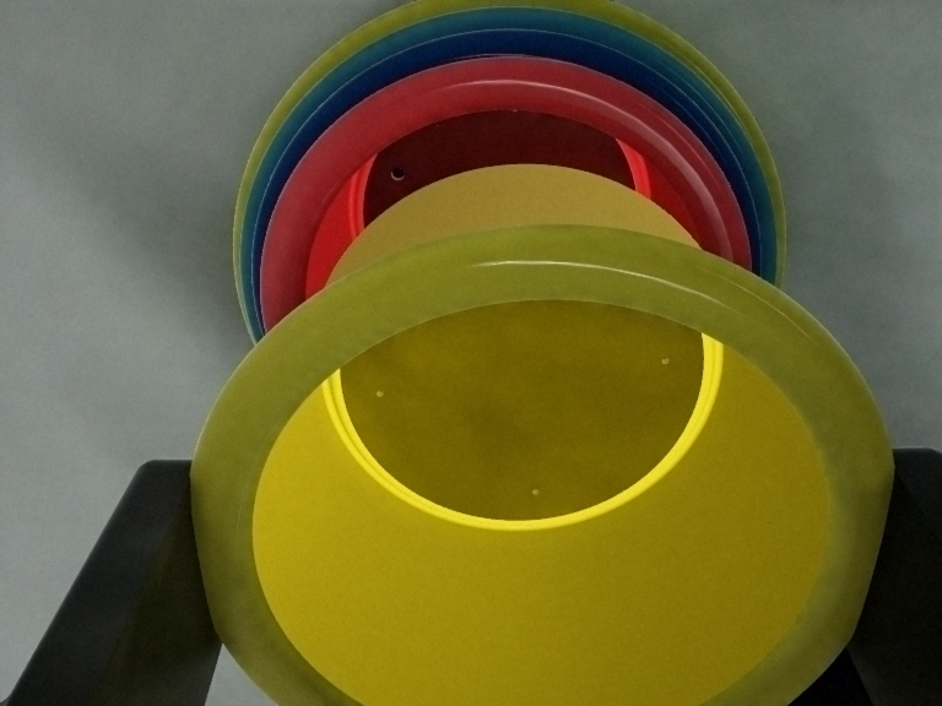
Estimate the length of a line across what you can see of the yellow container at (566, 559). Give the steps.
True span ≈ 5.8 cm
Opposite edges: (200, 435), (887, 435)
Span in pixels = 887 − 200 = 687 px
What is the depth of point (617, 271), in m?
0.073
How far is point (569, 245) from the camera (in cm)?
7.2
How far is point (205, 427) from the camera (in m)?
0.081
